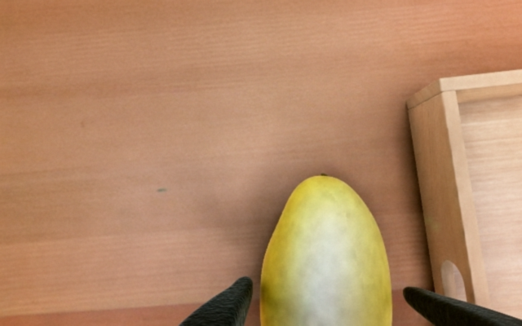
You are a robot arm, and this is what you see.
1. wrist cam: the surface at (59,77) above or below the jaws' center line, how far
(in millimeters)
To bring the jaws onto the surface at (59,77) vertically in the wrist view, the gripper should travel 127 mm up.
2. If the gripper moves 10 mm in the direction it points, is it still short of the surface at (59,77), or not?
Yes.
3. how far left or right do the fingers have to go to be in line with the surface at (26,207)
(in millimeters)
The side-to-side move that centers the gripper on the surface at (26,207) is 188 mm left.
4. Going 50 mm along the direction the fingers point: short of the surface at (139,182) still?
No.
